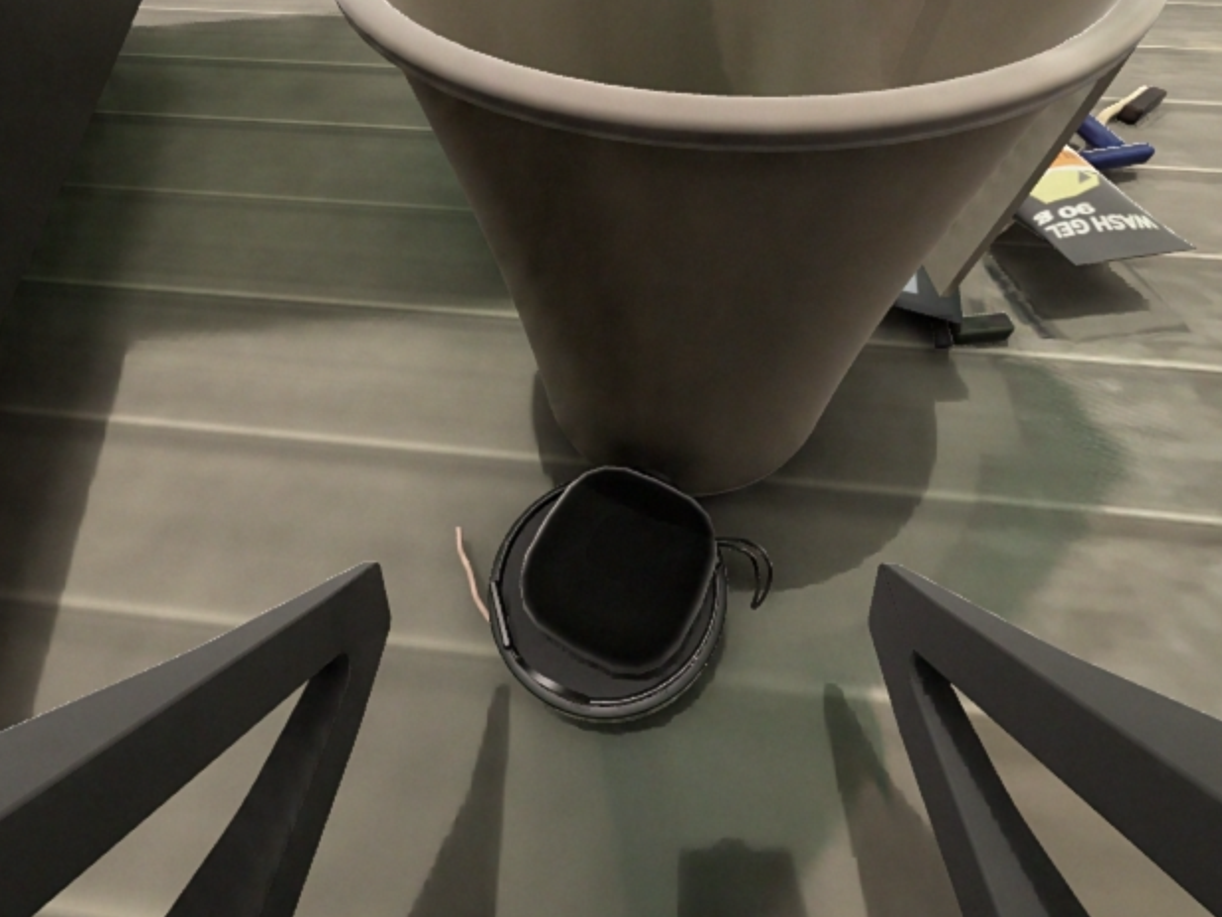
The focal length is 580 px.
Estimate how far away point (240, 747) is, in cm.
15.7
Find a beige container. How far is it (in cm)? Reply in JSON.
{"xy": [704, 44], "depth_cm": 18.0}
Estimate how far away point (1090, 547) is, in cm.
18.5
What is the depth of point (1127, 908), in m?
0.14
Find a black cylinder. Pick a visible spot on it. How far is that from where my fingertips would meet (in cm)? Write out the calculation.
Where the fingertips would meet: pixel (629, 592), depth ≈ 10.3 cm
Black cylinder: pixel (557, 611), depth ≈ 13.8 cm
Forward = object depth - fingertip depth = 13.8 - 10.3 = 3.5 cm
Right of the fingertips ≈ -1.7 cm
Down from the fingertips ≈ 1.7 cm
Distance = √(forward² + right² + down²) = √(3.5² + (-1.7)² + 1.7²) = 4.2 cm
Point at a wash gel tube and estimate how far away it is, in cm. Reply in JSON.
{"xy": [1084, 204], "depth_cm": 22.6}
